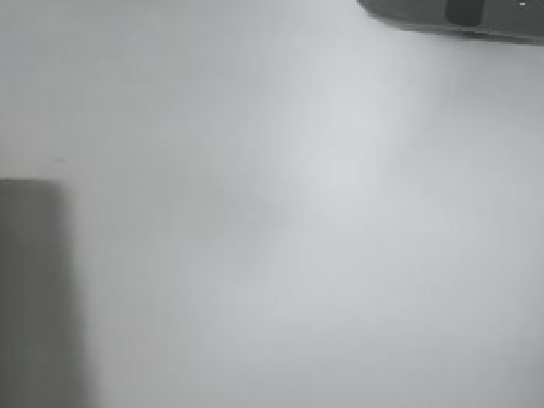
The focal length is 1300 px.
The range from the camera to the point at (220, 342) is 20 centimeters.
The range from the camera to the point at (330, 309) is 22 centimeters.
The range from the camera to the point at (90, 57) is 30 centimeters.
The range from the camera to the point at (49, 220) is 23 centimeters.
